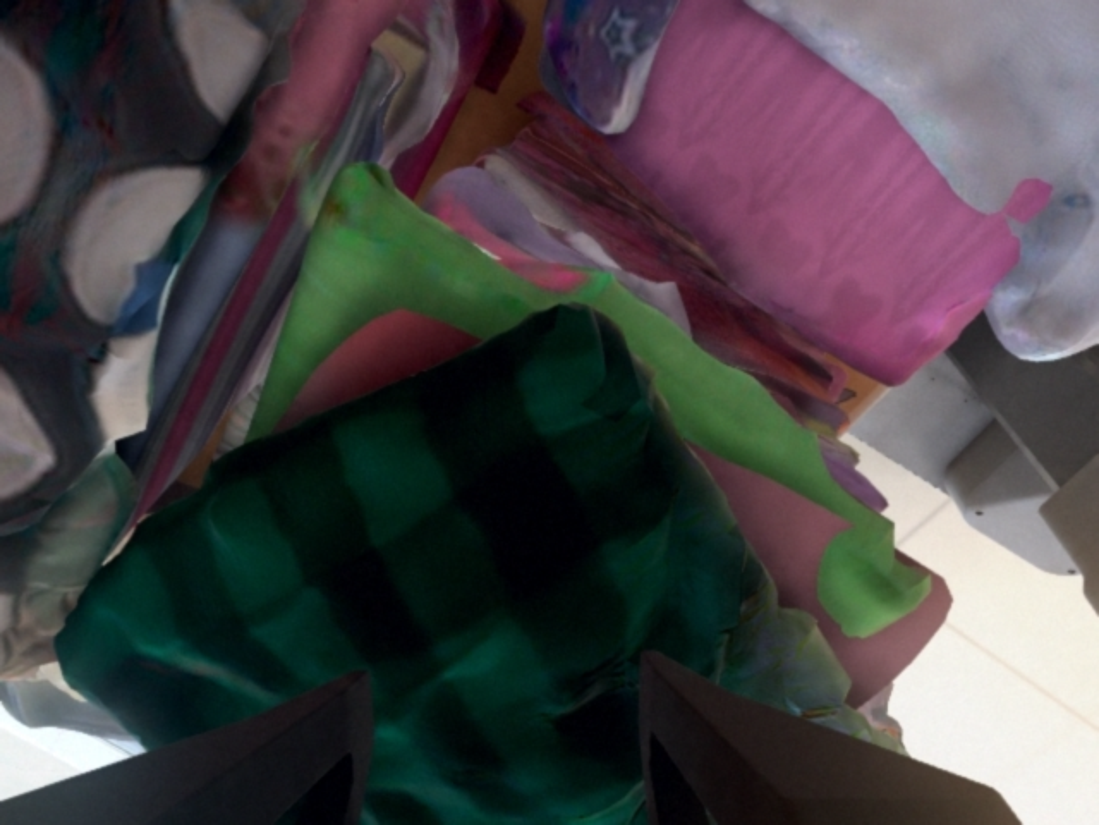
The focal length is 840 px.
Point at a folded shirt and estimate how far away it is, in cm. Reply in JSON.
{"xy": [792, 239], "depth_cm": 26.2}
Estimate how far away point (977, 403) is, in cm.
130.8
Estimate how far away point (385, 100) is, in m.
0.282
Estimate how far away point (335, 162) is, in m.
0.267
